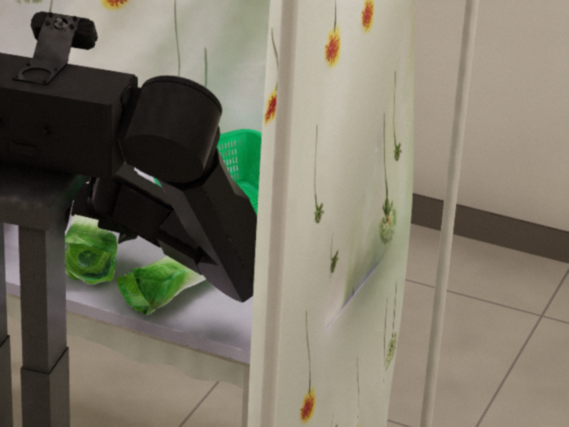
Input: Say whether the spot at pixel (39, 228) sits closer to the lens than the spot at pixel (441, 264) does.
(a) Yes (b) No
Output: (a)
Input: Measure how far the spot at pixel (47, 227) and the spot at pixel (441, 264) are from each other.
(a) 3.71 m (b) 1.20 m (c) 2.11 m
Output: (b)
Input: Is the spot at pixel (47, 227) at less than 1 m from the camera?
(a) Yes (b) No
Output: (b)
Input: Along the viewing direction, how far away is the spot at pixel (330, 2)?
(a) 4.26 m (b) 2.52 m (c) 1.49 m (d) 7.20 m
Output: (b)
